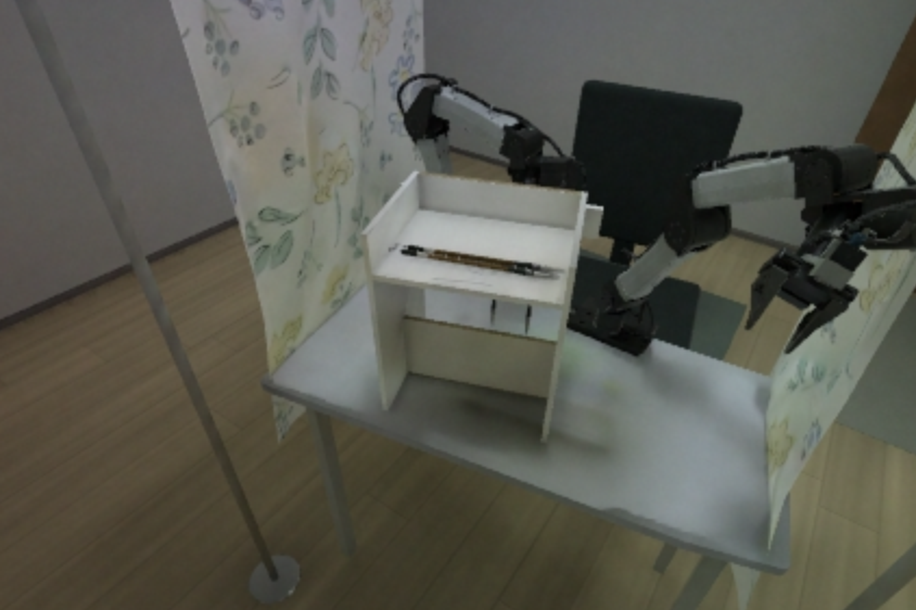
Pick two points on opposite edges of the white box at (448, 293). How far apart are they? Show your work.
Actual size ≈ 32.1 cm
Opposite edges: (366, 276), (568, 318)
Size in the image = √((568 − 366)² + (318 − 276)²) = 206 px
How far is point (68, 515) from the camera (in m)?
1.64
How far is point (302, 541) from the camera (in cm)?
160.9
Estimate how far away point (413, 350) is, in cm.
107.8
